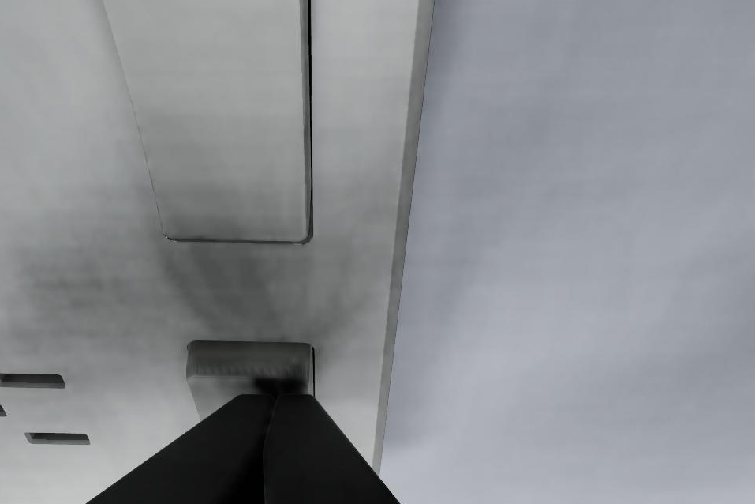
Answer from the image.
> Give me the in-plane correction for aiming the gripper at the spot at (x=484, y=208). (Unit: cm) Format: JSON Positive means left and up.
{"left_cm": -2.7, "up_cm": 1.4}
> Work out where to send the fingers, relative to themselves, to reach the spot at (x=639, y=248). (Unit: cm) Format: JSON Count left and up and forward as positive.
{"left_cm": -5.1, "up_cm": 0.7, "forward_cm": 3.1}
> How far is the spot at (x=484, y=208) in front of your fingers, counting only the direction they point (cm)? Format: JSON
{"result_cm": 2.9}
